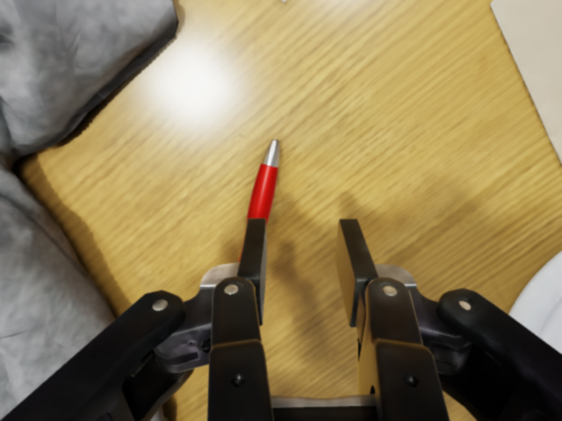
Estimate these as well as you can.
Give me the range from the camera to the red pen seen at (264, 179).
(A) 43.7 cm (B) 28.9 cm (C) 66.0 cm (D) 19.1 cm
D
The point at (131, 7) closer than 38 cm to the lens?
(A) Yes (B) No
A
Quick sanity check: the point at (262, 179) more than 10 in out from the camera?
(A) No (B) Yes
A
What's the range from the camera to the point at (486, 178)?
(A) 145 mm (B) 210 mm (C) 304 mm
B
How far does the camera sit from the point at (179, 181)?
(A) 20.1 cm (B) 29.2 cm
A
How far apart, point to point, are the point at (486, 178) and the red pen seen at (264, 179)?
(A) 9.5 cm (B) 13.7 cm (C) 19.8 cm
B
